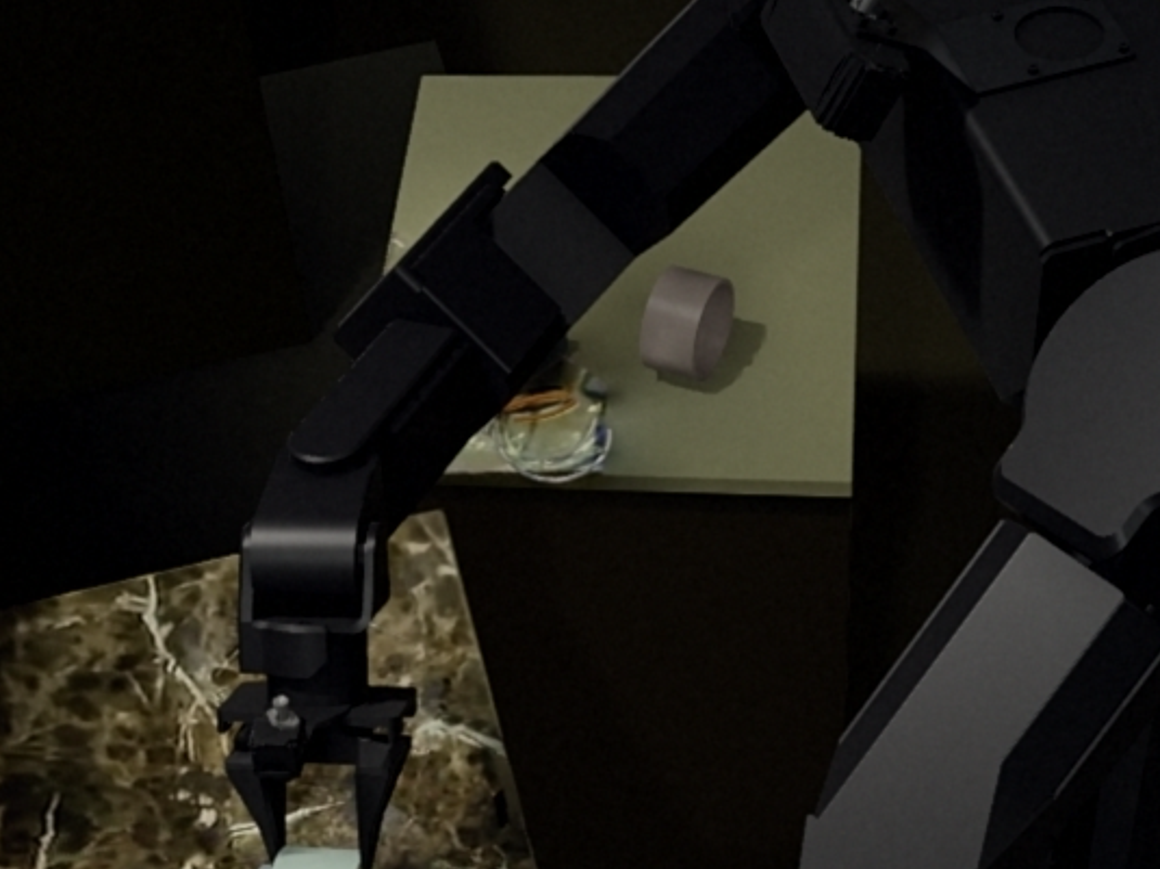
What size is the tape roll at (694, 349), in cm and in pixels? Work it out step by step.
Physical span ≈ 8.3 cm
Edge pixels: (674, 374), (700, 271)
Span in pixels = √((700 − 674)² + (374 − 271)²) = 106 px
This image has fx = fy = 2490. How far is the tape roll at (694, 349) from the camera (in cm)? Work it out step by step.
Depth = focal length × physical span ÷ span in pixels = 2490 × 8.3 ÷ 106 = 195.0 cm
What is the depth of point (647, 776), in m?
2.259
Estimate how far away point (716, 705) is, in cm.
216.4
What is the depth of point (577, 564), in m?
2.043
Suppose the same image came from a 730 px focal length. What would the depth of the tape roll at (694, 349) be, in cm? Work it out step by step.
Depth = focal length × physical span ÷ span in pixels = 730 × 8.3 ÷ 106 = 57.2 cm
